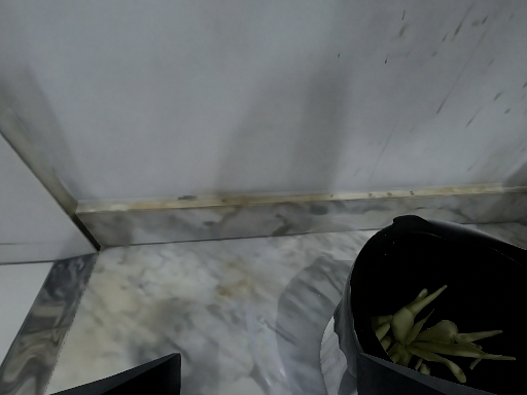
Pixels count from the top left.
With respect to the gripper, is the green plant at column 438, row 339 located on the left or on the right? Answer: right
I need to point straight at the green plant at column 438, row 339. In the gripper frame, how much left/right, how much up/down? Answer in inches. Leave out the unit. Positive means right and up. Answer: 9.0, -4.6
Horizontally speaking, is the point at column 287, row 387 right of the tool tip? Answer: yes
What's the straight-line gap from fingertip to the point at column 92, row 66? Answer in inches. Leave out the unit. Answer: 15.0
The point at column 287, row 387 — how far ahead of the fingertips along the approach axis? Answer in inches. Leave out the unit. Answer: 12.2
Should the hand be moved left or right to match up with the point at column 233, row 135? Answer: left
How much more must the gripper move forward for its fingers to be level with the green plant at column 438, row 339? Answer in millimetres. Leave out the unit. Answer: 240
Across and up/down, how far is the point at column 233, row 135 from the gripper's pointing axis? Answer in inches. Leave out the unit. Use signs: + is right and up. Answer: -2.0, 6.8
